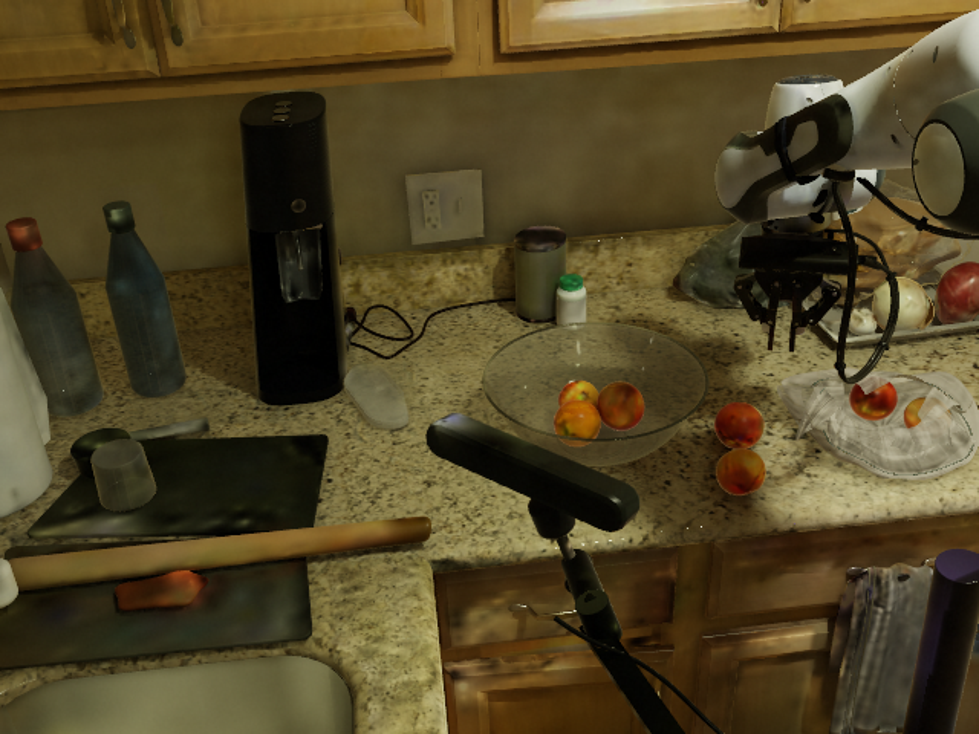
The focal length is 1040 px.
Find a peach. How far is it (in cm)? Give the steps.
Pixel: (863, 404)
Opposite edges: (849, 403), (897, 400)
Span in pixels = √((897 − 849)² + (403 − 400)²) = 48 px
Real span ≈ 6.3 cm
Depth = focal length × real span / span in pixels = 1040 × 6.3 / 48 = 136.5 cm
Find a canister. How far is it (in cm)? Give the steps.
Pixel: (530, 243)
Opposite edges: (540, 226), (540, 323)
Span in pixels = 323 − 226 = 97 px
Real span ≈ 16.1 cm
Depth = focal length × real span / span in pixels = 1040 × 16.1 / 97 = 172.6 cm
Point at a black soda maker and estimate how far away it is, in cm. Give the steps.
Pixel: (297, 297)
Opposite edges: (283, 91), (303, 403)
Span in pixels = √((303 − 283)² + (403 − 91)²) = 313 px
Real span ≈ 44.5 cm
Depth = focal length × real span / span in pixels = 1040 × 44.5 / 313 = 147.9 cm
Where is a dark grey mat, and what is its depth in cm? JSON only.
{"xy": [61, 624], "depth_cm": 115.4}
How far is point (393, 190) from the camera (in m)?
1.690
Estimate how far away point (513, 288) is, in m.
1.783
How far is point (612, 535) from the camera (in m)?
1.257
